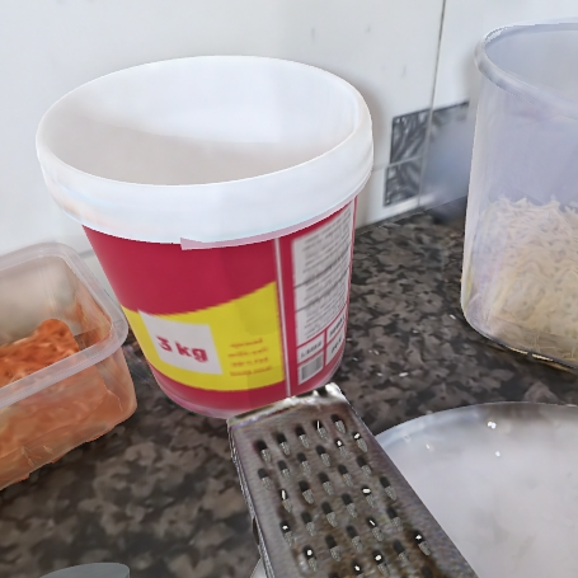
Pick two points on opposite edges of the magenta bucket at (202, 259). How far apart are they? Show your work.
Physical span: about 15.3 cm
Opposite edges: (103, 268), (369, 177)
Apparent span = sqrt((369 - 103)^2 + (268 - 177)^2) = 281 px
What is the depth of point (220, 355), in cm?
30.5
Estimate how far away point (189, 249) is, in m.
0.247
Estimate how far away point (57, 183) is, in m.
0.243
